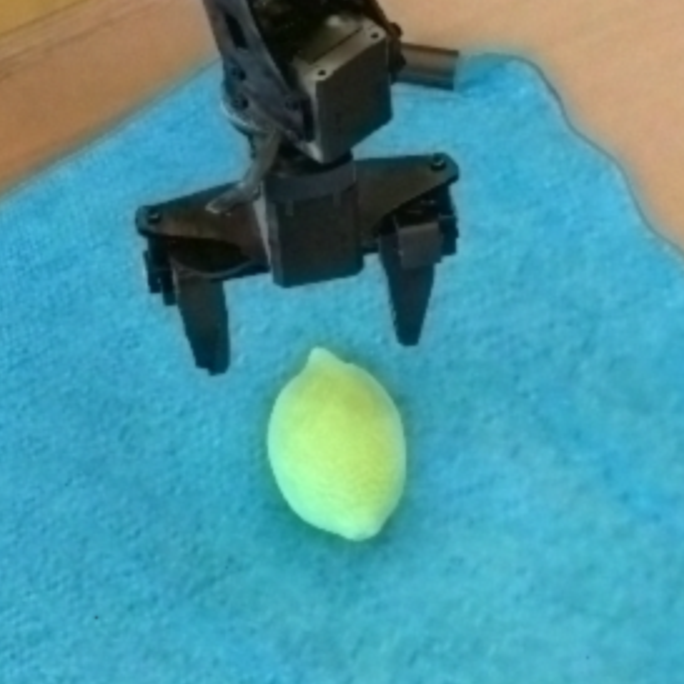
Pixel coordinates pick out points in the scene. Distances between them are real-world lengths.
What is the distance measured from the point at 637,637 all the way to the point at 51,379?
21.0 centimetres

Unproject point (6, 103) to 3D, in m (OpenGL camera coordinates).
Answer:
(-0.112, 0.079, -1.950)

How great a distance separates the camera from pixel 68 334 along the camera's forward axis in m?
1.914

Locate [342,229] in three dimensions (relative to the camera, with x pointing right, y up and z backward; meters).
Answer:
(0.000, 0.034, -1.769)

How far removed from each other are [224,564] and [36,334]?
102 millimetres

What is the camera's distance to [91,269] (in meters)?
1.924

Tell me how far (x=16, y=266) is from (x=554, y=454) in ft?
0.618

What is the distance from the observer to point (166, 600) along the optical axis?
187.7 cm

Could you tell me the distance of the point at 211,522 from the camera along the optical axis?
1.888 metres

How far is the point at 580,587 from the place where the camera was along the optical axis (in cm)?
188.0

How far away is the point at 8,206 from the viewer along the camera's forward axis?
1.932m

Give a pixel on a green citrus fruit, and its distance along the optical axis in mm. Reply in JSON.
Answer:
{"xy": [316, 457], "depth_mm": 1855}

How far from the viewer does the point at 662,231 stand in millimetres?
1933

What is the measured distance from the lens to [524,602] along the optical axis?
1878 millimetres
